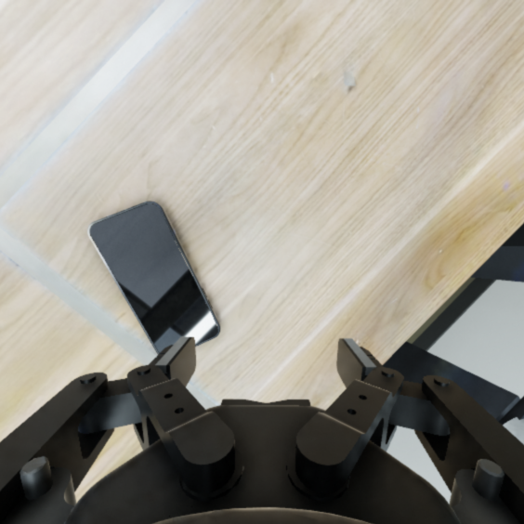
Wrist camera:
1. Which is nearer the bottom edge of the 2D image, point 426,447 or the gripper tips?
point 426,447
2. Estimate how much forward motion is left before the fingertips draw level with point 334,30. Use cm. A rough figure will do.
roughly 18cm
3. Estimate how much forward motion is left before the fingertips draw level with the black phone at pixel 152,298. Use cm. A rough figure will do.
roughly 12cm
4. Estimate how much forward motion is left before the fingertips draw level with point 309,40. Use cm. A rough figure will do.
roughly 18cm
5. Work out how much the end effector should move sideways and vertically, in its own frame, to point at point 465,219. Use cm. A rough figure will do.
right: 27cm; up: 9cm
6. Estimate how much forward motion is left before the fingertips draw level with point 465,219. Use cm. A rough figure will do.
roughly 21cm
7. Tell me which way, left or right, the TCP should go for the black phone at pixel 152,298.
left
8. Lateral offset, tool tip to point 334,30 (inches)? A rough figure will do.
right: 3in
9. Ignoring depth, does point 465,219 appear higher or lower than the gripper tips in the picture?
higher
